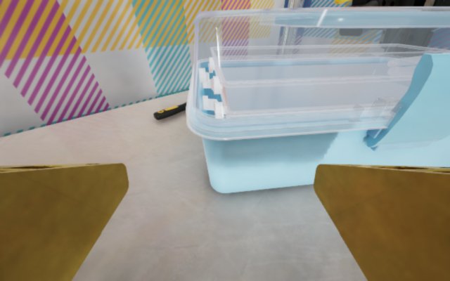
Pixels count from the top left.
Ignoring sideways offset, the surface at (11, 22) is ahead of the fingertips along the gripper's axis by 14.5cm.
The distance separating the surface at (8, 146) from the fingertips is 26.7cm.
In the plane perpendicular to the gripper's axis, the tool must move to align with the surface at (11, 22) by 25.0cm left and 12.1cm up.
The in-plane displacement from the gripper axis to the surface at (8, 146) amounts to 24.7cm left and 1.8cm down.
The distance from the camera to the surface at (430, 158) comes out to 12.9cm.
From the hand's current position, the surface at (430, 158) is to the right.
